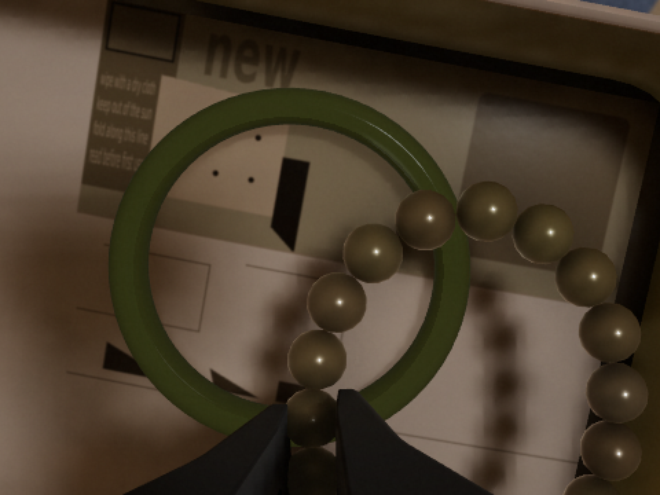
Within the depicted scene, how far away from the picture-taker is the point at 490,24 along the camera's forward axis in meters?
0.128

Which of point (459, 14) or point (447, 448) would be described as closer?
point (459, 14)

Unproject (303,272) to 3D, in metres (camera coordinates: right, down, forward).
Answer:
(-0.005, 0.005, 0.162)

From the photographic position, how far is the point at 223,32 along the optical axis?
6.19 inches

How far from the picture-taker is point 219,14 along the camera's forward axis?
0.160 metres

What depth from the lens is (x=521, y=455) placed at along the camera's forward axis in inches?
6.52

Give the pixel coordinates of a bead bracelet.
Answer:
(321,354)

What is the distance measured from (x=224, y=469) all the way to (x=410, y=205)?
5.0 centimetres

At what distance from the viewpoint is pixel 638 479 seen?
151 mm

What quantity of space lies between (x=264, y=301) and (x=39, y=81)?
63 millimetres

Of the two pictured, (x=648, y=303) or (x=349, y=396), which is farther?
(x=648, y=303)

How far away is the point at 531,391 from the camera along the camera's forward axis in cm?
16.4

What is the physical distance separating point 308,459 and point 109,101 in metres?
0.083

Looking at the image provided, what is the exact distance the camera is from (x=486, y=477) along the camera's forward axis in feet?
0.545

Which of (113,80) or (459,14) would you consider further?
(113,80)

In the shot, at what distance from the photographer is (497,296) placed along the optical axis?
0.162 meters

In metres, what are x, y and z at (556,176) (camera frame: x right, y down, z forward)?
(0.046, -0.014, 0.158)

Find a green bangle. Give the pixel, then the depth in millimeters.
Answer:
(201, 128), 148 millimeters

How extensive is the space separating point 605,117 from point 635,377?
6.0 cm
